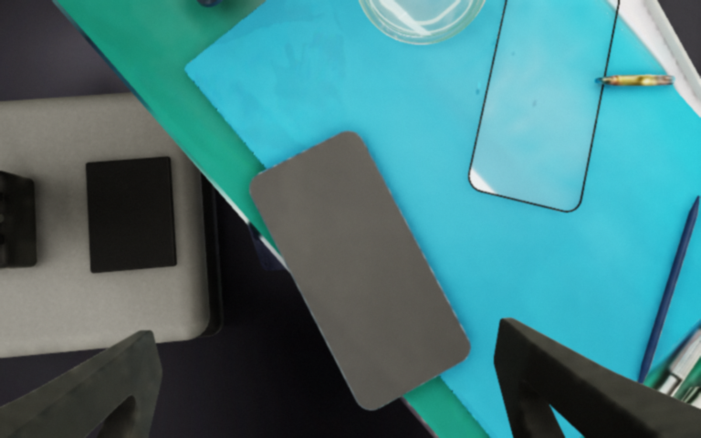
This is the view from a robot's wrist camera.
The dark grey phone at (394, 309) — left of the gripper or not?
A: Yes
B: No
B
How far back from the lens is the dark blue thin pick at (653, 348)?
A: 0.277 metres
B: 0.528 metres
A
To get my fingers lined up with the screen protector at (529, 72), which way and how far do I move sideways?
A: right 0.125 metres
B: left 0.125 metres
A
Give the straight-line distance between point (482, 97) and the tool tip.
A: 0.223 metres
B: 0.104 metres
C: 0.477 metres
A
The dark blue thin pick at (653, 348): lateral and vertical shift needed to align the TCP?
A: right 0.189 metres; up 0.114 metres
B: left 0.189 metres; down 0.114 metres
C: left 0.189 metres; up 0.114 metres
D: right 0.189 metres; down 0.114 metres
D
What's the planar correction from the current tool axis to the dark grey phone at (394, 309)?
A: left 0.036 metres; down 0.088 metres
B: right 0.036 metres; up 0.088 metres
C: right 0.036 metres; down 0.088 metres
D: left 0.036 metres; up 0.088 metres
C
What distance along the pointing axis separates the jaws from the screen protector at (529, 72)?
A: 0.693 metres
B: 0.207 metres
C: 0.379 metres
B
